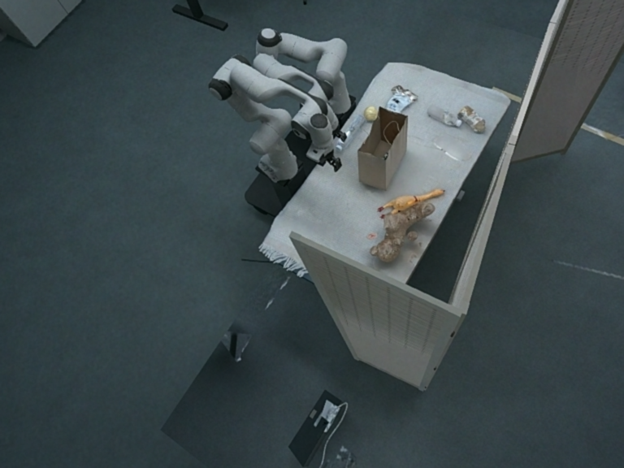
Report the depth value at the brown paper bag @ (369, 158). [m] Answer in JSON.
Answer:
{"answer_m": 2.26}
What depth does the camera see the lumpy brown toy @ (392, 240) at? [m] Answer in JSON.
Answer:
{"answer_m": 2.21}
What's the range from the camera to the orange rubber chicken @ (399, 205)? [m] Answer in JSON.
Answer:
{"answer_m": 2.33}
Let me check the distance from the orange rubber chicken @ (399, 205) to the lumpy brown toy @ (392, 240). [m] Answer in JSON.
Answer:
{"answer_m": 0.21}
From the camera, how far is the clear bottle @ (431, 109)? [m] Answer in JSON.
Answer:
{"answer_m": 2.54}
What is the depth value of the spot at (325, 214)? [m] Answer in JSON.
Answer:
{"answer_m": 2.44}
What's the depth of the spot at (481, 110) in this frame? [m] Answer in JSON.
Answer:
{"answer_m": 2.55}
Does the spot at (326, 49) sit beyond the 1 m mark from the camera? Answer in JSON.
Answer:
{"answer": true}
